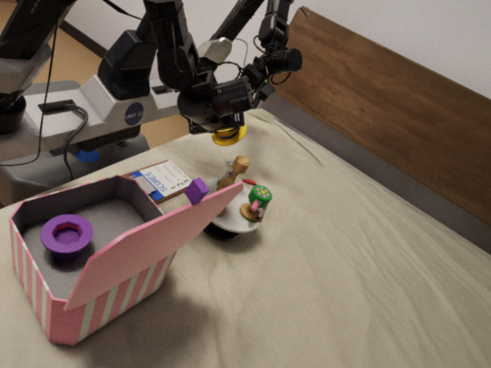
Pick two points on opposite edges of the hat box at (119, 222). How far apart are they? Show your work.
Actual size ≈ 23.2 cm
Edge pixels: (92, 181), (160, 284)
Size in the image = √((160 - 92)² + (284 - 181)²) = 123 px
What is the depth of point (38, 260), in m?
0.460
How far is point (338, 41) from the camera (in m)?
1.295
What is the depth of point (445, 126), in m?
1.184
